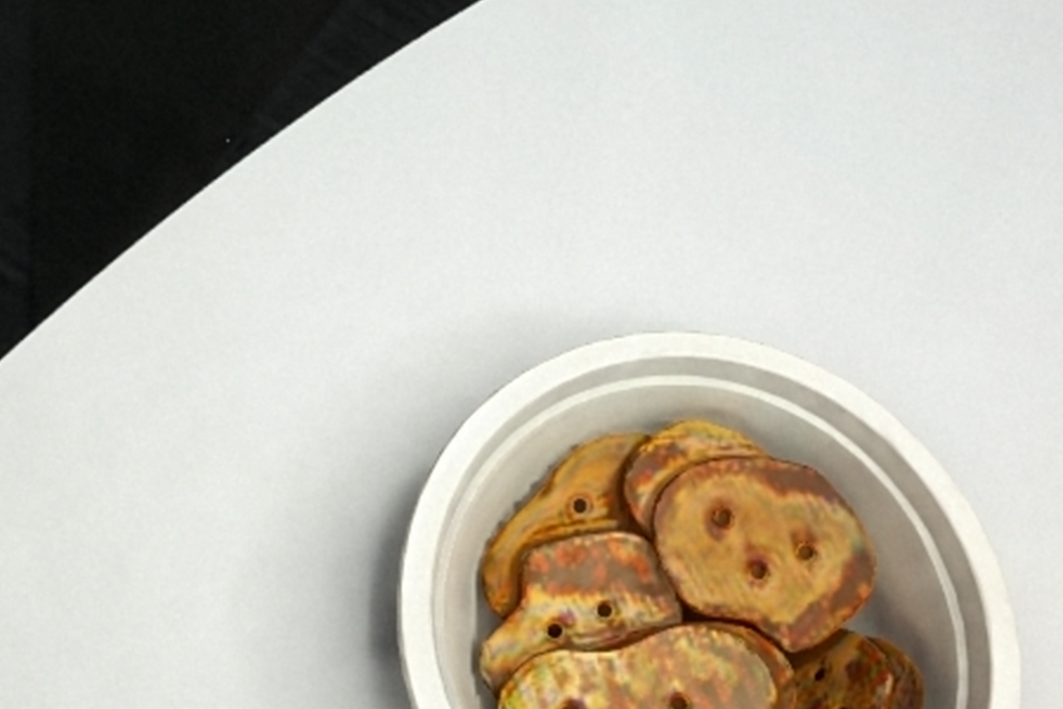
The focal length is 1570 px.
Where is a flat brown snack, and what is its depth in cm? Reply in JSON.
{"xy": [572, 573], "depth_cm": 41.4}
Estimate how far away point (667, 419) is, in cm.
43.4
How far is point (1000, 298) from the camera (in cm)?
51.1
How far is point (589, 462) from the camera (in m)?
0.425
